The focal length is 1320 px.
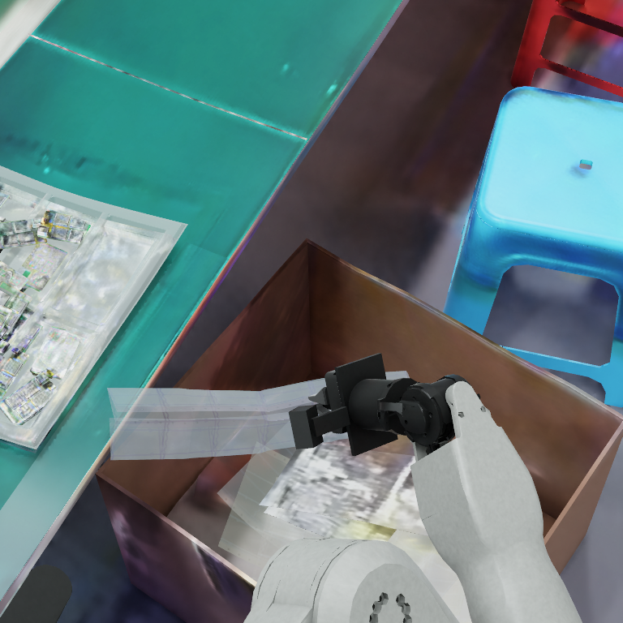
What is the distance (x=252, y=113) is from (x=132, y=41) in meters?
0.22

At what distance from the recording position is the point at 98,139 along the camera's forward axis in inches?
69.03

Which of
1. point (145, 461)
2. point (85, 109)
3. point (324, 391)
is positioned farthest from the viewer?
point (145, 461)

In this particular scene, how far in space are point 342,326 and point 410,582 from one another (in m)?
1.16

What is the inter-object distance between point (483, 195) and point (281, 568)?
115.0 cm

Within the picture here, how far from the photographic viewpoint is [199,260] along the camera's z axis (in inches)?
64.48

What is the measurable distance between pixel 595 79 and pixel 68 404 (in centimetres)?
149.9

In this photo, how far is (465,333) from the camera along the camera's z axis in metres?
1.96

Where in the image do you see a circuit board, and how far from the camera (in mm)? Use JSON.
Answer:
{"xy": [15, 359], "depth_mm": 1532}

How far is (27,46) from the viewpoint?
185.4 centimetres

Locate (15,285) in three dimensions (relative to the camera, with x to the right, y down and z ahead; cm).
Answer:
(-35.5, -3.2, 158.2)

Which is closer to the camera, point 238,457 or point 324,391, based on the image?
point 324,391

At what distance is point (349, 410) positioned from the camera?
1.47 m

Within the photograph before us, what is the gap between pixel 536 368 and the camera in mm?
1908

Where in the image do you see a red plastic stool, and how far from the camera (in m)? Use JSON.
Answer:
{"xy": [526, 58], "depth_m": 2.675}

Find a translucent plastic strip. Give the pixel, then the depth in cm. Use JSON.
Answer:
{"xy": [179, 431], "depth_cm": 151.5}

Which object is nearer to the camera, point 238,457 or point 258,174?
point 258,174

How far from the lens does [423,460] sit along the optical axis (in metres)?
1.37

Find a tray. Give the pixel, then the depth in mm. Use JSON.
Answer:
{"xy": [99, 302], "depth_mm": 1582}

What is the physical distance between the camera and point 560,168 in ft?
6.93

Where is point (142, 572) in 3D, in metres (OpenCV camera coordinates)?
(-0.263, 0.405, 2.049)
